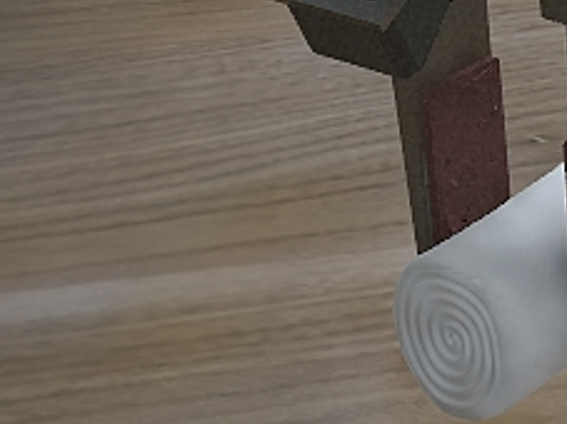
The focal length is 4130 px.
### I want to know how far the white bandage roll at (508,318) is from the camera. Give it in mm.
Looks like 742 millimeters.

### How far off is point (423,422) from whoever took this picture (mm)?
That's 888 millimeters.

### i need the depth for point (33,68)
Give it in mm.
Roughly 1031 millimeters from the viewpoint.

